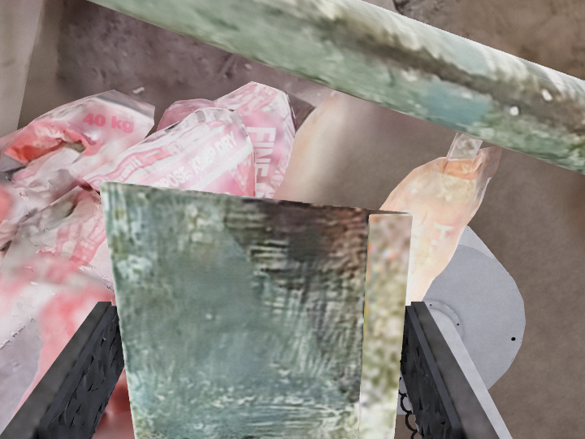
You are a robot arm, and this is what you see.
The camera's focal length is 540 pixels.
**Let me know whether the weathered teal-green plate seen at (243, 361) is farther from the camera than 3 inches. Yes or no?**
Yes.

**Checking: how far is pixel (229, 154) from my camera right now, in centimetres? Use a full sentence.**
In camera coordinates, pixel (229, 154) has a depth of 108.0 centimetres.

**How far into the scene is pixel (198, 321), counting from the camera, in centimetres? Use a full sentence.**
Pixel (198, 321) lies at roughly 16.2 centimetres from the camera.

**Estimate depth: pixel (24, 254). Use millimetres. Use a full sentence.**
Pixel (24, 254) lies at roughly 914 millimetres from the camera.

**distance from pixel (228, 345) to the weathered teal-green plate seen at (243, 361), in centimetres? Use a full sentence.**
The distance of pixel (228, 345) from the weathered teal-green plate seen at (243, 361) is about 0.7 centimetres.

